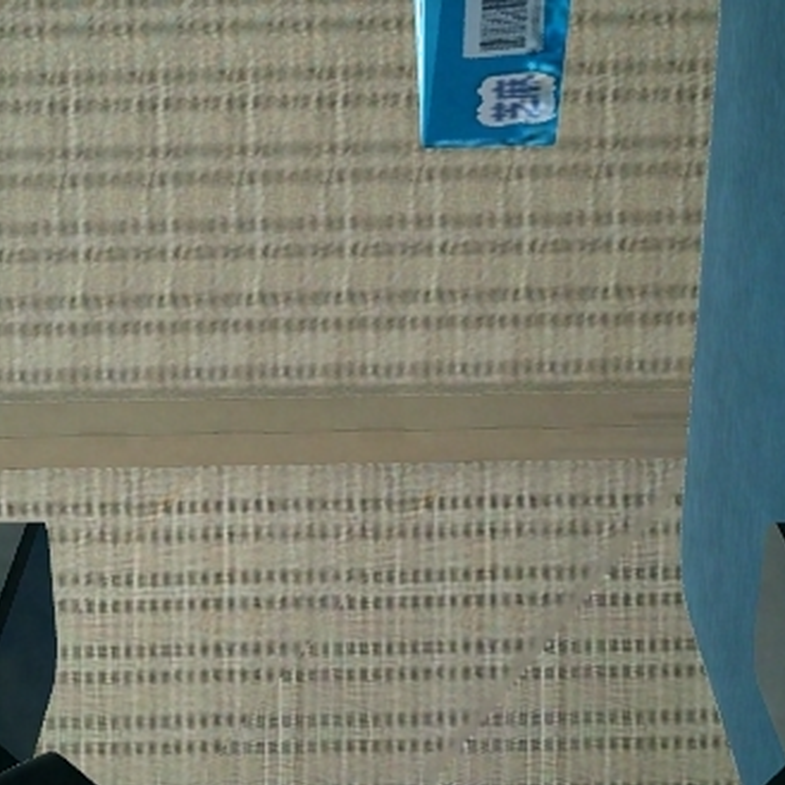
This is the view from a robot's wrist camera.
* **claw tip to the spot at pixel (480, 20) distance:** 39.7cm.
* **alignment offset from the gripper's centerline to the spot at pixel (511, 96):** 5.0cm to the right, 4.3cm down.
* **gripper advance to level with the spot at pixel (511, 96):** 41.2cm.
